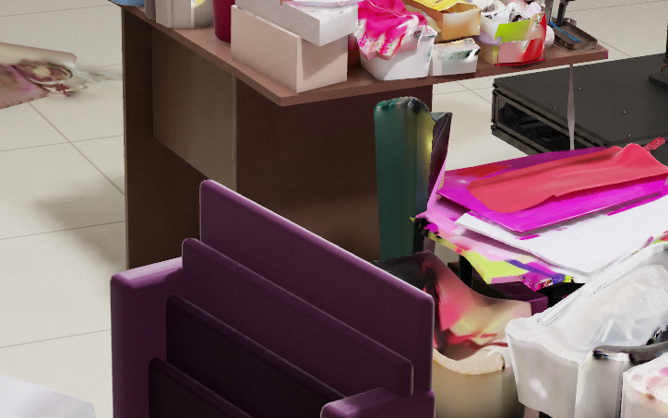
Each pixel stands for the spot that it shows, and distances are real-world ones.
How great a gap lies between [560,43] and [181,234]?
108.1cm

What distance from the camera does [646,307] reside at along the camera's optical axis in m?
4.059

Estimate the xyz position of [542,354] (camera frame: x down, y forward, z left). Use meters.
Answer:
(0.247, 3.976, -0.352)

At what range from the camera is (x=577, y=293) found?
412.1cm

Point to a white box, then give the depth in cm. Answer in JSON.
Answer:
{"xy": [330, 28], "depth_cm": 439.3}

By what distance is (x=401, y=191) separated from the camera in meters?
4.503

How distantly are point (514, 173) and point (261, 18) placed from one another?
0.584 metres

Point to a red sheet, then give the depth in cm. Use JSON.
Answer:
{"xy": [504, 187], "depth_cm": 455.0}

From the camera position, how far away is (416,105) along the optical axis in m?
4.392

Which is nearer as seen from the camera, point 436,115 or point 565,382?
point 565,382

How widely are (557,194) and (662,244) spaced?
0.325 meters

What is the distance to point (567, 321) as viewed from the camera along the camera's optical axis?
4.042 meters

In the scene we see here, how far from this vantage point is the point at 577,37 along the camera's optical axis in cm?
483.1

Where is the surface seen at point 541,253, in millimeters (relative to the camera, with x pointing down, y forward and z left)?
(81, 4290, -378)

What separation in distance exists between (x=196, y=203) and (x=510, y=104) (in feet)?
2.662

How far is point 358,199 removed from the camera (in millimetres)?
4882

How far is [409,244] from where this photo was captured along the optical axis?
452.1cm

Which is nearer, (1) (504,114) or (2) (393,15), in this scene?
(2) (393,15)
